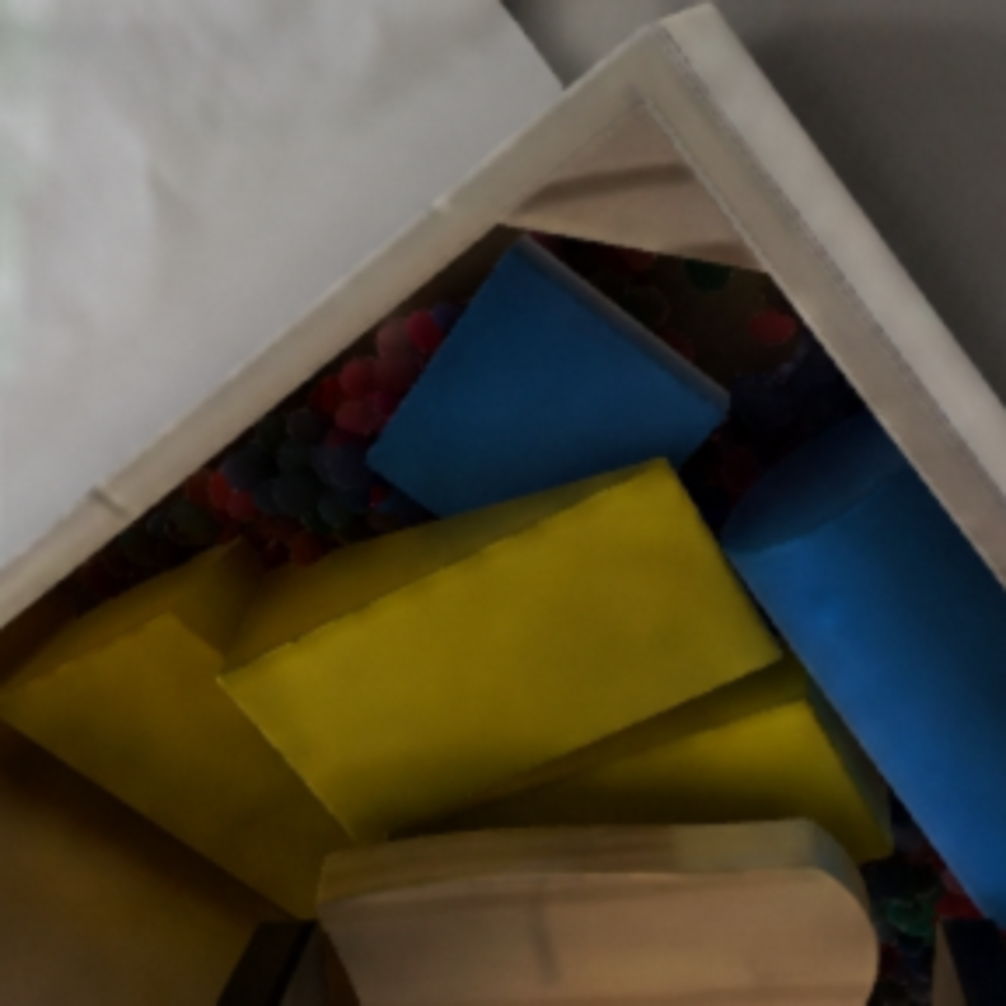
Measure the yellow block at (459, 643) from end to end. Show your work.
True span ~ 5.9 cm
Endpoints: (262, 730), (712, 534)
Span in the image = sqrt((712 - 262)**2 + (730 - 534)**2) = 491 px
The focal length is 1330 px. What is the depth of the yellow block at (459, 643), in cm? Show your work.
Depth = focal length * true span / span in the image = 1330 * 5.9 / 491 = 16.0 cm
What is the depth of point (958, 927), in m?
0.157
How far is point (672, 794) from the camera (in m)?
0.166
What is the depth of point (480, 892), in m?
0.156
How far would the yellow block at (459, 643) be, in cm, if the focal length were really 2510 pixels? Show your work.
Depth = focal length * true span / span in the image = 2510 * 5.9 / 491 = 30.2 cm
